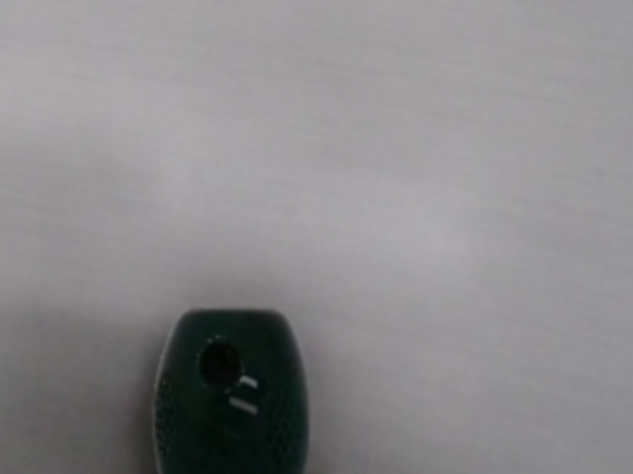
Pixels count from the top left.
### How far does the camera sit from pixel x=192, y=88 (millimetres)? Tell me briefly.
145 mm.

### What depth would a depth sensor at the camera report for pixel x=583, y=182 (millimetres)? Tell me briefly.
167 mm, roughly.

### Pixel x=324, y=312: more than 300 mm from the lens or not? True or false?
False.

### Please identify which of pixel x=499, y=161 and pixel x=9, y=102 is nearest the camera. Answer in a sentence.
Pixel x=9, y=102 is nearer.

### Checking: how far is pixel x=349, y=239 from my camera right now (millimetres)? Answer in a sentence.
Its depth is about 146 mm.

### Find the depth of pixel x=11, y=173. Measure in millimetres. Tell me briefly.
125 mm from the camera.

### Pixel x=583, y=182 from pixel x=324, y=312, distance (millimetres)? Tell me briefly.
Around 94 mm.

